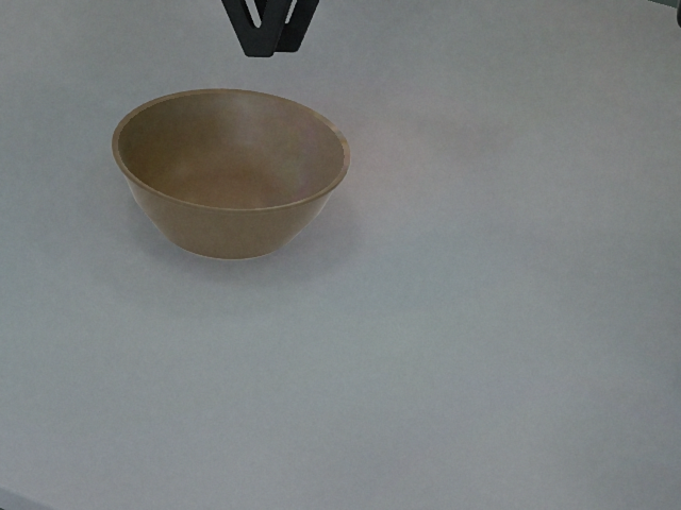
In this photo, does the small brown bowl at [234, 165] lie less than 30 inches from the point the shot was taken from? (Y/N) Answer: N
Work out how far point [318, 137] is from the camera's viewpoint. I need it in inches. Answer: About 38.2 inches
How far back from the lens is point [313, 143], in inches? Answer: About 38.3 inches
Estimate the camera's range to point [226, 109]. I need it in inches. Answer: About 38.9 inches
